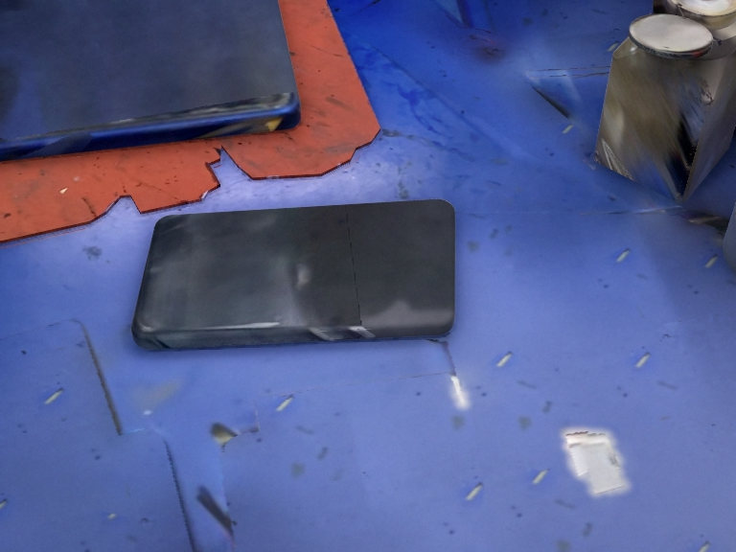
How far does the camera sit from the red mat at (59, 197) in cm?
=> 64.1 centimetres
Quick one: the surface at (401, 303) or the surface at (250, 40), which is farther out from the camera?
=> the surface at (250, 40)
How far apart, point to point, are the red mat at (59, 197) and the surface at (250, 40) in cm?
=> 12.8 centimetres
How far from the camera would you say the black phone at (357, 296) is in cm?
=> 59.4 centimetres
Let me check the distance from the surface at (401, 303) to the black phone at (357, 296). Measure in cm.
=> 1.9 centimetres
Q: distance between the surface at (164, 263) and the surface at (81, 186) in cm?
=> 7.0 centimetres
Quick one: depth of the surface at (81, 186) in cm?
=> 64.5 centimetres
